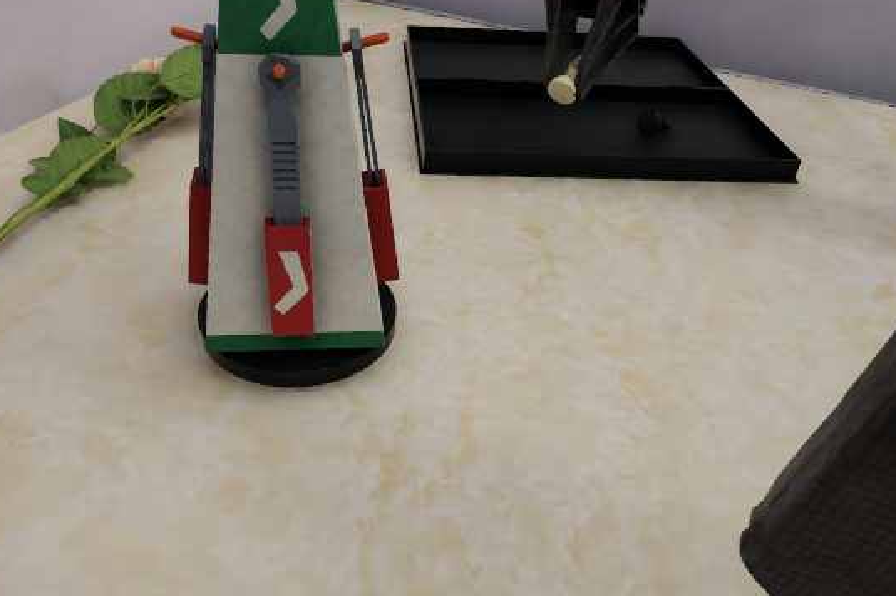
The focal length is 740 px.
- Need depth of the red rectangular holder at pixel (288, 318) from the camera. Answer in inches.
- ~14.2 inches
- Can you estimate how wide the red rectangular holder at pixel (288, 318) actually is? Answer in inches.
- ~0.8 inches
